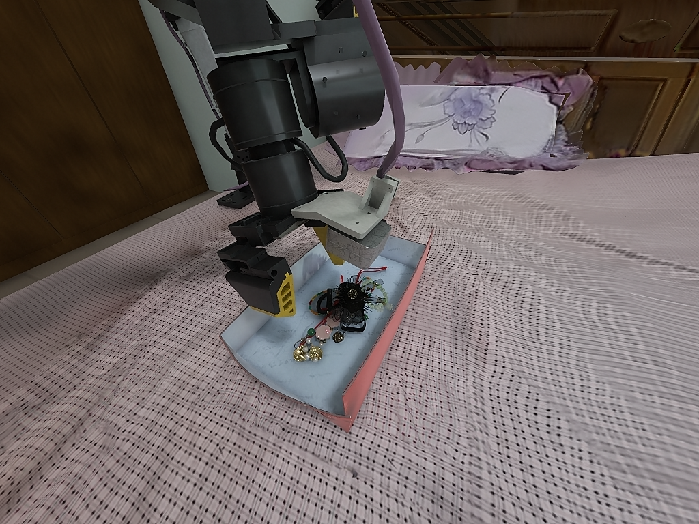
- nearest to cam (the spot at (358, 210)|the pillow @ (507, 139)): the spot at (358, 210)
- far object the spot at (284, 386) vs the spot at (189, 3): the spot at (284, 386)
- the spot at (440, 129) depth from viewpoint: 73.7cm
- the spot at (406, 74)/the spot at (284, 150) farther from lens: the spot at (406, 74)
